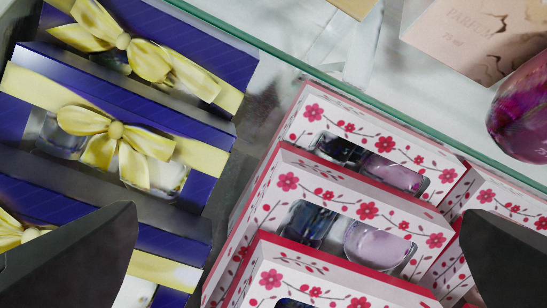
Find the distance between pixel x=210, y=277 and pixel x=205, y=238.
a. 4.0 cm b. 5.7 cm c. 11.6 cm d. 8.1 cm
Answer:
c
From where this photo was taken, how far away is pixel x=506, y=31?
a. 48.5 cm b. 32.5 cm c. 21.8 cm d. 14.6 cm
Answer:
c
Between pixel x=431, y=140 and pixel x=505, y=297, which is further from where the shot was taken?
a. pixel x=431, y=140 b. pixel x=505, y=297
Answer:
a
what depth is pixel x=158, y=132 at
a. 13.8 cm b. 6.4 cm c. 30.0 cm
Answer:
c
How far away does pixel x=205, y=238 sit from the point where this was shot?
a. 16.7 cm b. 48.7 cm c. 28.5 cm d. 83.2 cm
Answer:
c
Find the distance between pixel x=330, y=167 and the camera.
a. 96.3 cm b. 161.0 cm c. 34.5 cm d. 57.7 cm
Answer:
c
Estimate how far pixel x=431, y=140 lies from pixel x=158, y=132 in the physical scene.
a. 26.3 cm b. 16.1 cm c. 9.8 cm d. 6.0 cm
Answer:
a
